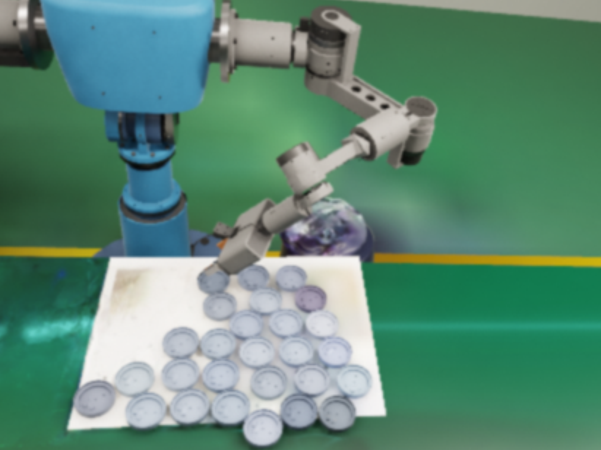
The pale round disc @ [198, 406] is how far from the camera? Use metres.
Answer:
Roughly 1.09 m
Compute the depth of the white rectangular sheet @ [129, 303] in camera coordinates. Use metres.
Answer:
Roughly 1.24 m
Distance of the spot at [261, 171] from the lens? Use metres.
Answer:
Roughly 2.73 m
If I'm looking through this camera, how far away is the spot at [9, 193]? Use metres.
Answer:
Roughly 2.53 m
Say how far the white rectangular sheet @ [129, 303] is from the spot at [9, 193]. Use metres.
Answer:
Roughly 1.53 m
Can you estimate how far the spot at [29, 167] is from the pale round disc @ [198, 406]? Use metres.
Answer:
Roughly 1.88 m
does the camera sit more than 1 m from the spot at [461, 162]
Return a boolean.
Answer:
True
